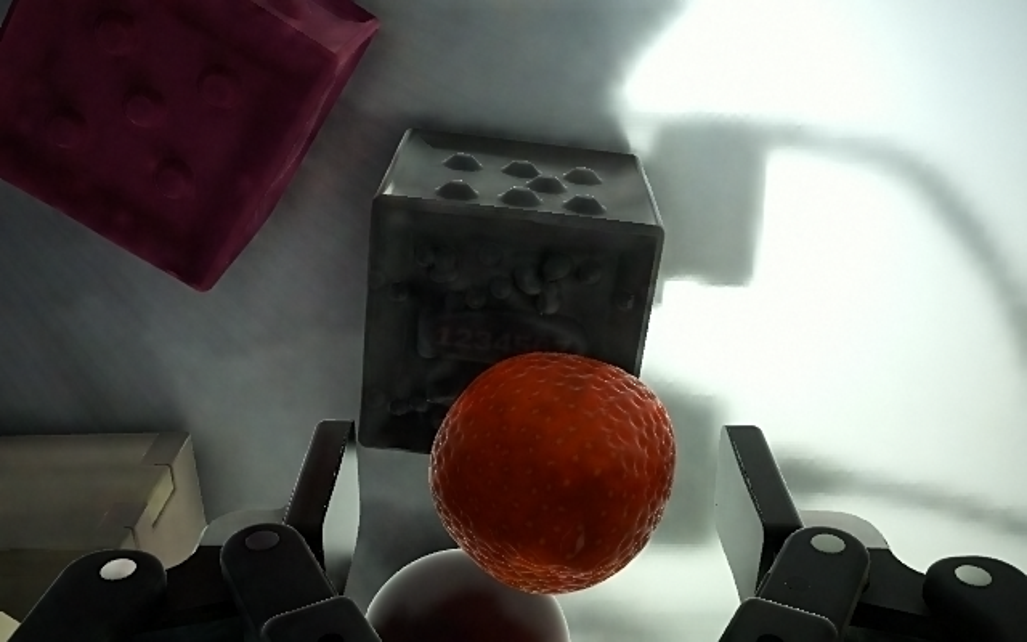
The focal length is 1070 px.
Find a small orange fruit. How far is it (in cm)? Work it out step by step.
Position in the image: (506, 451)
Endpoints: (497, 579), (606, 362)
Apparent size = sqrt((606 - 497)^2 + (579 - 362)^2) = 243 px
True size: about 4.2 cm
Depth = focal length * true size / apparent size = 1070 * 4.2 / 243 = 18.5 cm
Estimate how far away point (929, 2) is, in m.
0.235
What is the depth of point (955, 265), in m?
0.259
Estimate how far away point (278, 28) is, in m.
0.187
